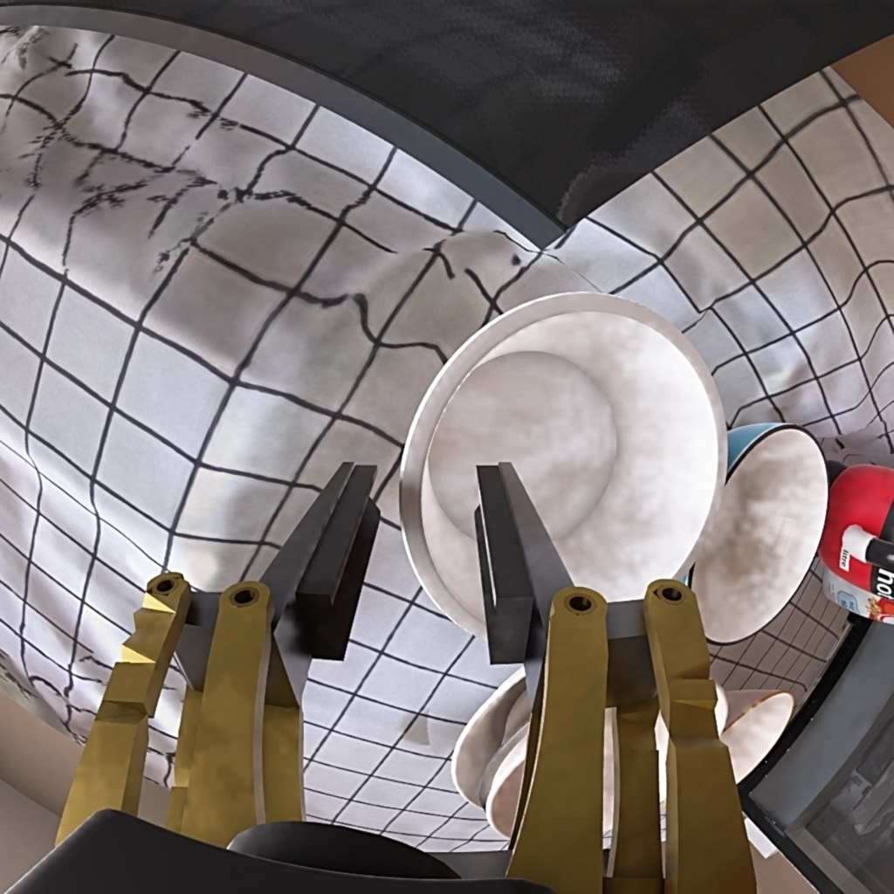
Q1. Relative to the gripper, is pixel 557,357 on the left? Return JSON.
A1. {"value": false}

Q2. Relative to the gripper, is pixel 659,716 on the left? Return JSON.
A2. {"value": false}

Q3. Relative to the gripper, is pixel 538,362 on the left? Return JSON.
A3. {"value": false}

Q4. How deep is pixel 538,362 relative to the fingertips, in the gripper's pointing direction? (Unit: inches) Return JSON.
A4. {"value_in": 3.3}

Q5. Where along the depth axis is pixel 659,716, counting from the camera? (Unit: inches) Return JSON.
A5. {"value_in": 9.9}

